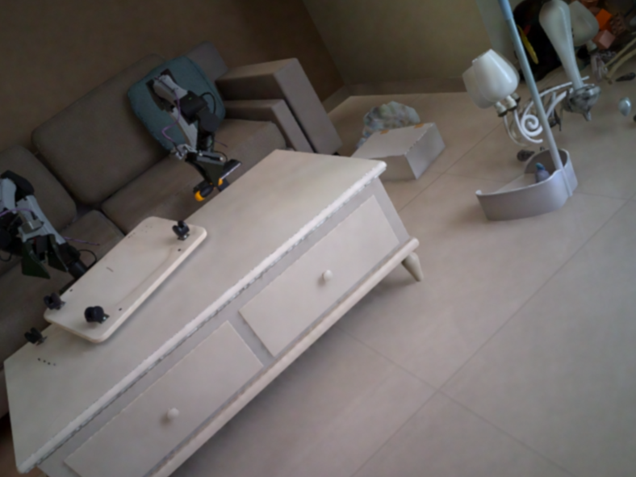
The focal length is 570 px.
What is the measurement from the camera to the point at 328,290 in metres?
1.629

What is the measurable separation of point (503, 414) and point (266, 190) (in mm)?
1018

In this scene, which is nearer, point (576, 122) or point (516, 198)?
point (516, 198)

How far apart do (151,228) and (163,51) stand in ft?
5.428

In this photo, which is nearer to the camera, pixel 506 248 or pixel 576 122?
pixel 506 248

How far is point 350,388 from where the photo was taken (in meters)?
1.591

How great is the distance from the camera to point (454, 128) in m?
2.618

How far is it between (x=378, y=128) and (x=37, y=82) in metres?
1.740

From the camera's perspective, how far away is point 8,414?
255.8 centimetres

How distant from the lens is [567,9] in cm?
193.5

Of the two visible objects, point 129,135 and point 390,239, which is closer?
point 390,239

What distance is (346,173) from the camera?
1679 mm

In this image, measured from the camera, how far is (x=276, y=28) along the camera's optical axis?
349.7 centimetres

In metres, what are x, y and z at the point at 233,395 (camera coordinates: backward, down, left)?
(-1.542, 0.426, 0.230)

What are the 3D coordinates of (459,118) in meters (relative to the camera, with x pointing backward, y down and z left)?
(-2.683, -0.554, -0.655)

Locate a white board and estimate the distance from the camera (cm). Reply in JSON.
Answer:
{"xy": [92, 303], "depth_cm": 168.8}

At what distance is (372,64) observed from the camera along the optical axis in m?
3.395

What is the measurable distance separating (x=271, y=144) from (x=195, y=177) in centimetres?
36.6
